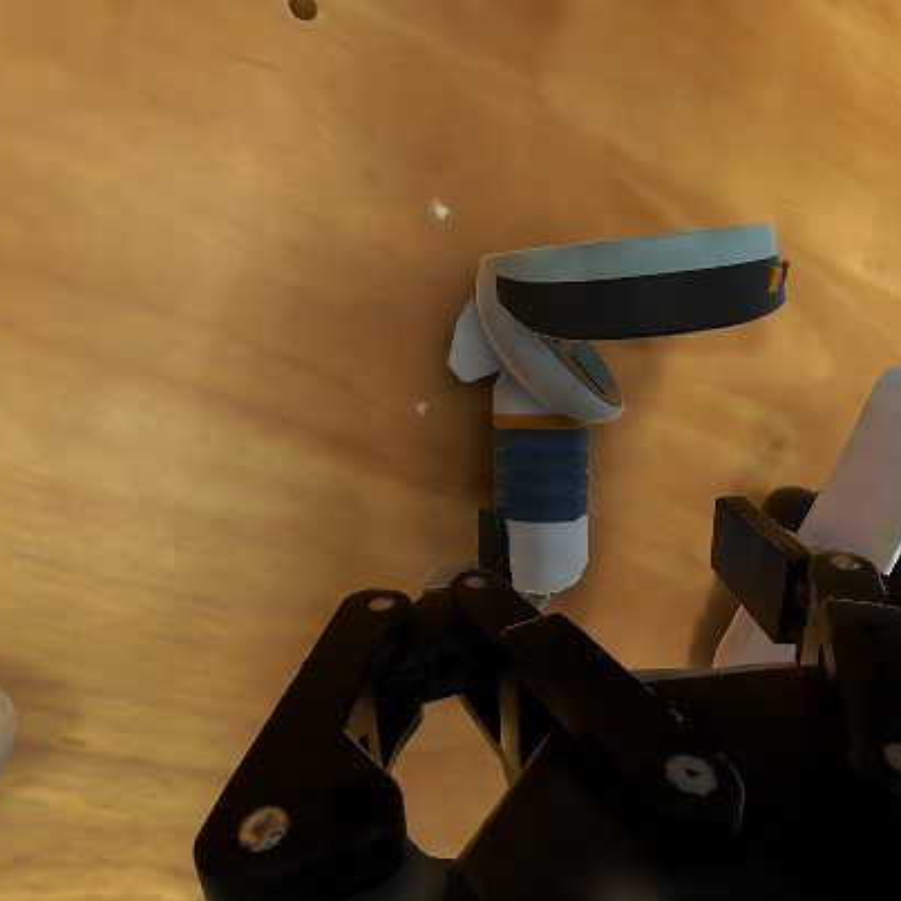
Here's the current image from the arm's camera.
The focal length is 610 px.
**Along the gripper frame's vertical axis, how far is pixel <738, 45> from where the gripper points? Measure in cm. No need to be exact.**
16cm up.

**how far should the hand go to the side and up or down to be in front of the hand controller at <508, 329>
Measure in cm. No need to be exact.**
3cm to the left / 5cm up.

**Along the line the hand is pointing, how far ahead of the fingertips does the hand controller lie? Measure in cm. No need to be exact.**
3cm.

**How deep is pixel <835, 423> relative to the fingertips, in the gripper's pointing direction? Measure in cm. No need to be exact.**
13cm.

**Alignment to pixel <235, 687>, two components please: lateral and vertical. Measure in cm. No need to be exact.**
12cm to the left / 7cm down.

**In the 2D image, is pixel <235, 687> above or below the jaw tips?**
Below.

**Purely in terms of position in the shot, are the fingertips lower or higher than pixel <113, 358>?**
Lower.

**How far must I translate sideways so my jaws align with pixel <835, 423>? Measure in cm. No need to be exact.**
14cm to the right.

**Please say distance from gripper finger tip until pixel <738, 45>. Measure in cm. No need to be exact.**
23cm.

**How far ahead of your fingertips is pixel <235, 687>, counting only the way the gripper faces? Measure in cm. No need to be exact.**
2cm.

